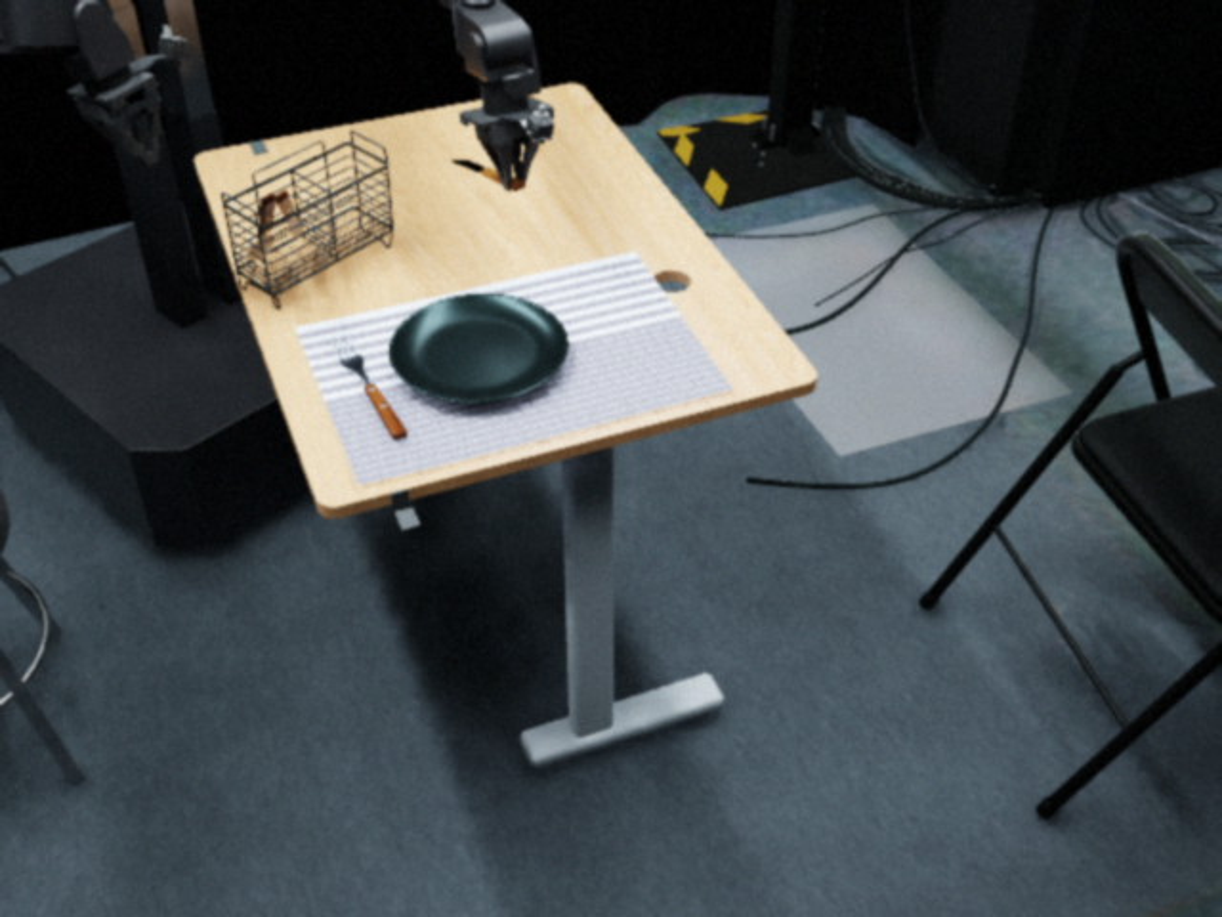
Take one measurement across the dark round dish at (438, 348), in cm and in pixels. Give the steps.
Actual size ≈ 21.1 cm
Edge pixels: (389, 347), (568, 347)
Apparent size = 568 - 389 = 179 px
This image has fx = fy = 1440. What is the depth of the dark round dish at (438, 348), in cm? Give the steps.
Distance from the camera = focal length × actual size / apparent size = 1440 × 21.1 / 179 = 169.7 cm
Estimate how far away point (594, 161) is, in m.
2.059
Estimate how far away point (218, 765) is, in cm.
205.9
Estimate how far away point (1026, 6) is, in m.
2.864
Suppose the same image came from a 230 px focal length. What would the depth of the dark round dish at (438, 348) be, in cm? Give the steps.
Distance from the camera = focal length × actual size / apparent size = 230 × 21.1 / 179 = 27.1 cm
